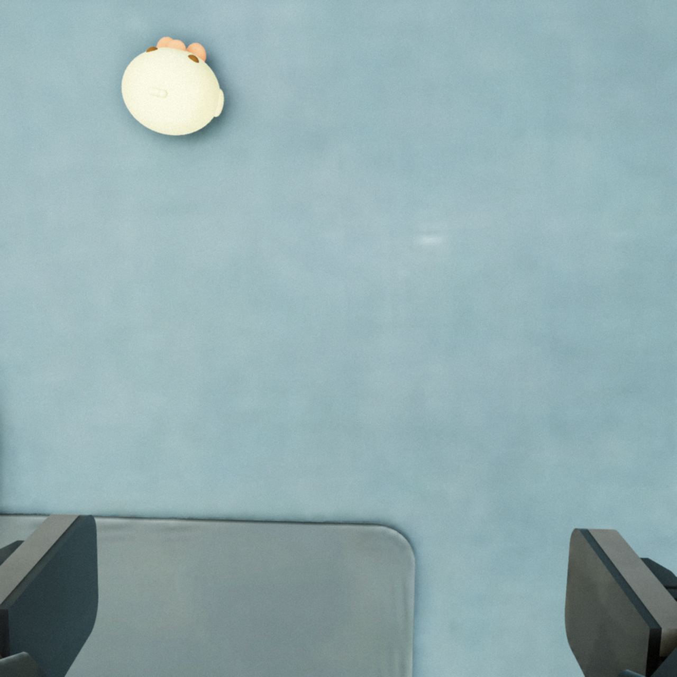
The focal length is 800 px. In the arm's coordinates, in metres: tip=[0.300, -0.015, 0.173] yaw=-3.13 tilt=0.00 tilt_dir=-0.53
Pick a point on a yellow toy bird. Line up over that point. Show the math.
Yellow toy bird: pixel (162, 76)
Going straight down, the gripper lands at: (342, 374)
Error right in the image ~ -0.062 m
Error up in the image ~ 0.108 m
Image right, in the arm's axes = (cos(yaw), sin(yaw)) = (cos(-3.13), sin(-3.13)) = (-1.000, -0.012)
Image up, in the arm's axes = (-sin(yaw), cos(yaw)) = (0.012, -1.000)
Move = error right * image right + error up * image up = -0.062 * (-1.000, -0.012) + 0.108 * (0.012, -1.000) = (0.063, -0.107) m
Goal = tip + move = (0.300, -0.015) + (0.063, -0.107) = (0.363, -0.122) m
Length of the move = sqrt(0.063**2 + (-0.107)**2) = 0.124 m
Lined up to begin with (within 0.02 m)? 0.124 >= 0.02, so no
